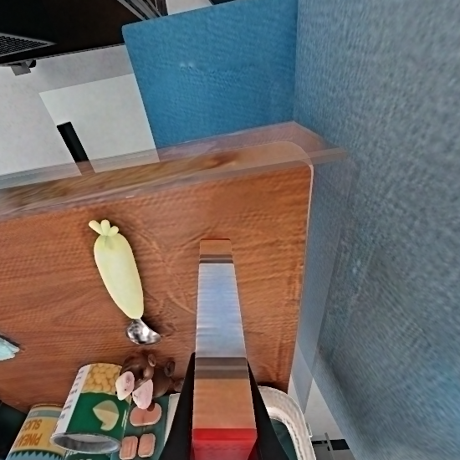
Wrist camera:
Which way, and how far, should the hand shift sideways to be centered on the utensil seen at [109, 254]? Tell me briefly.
63 mm to the left.
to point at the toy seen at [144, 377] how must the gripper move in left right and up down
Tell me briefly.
About 67 mm to the left and 126 mm down.
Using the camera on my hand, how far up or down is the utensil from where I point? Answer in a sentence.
The utensil is 28 mm up.
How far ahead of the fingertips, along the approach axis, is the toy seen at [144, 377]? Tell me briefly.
95 mm or so.
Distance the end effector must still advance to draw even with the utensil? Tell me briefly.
44 mm or so.
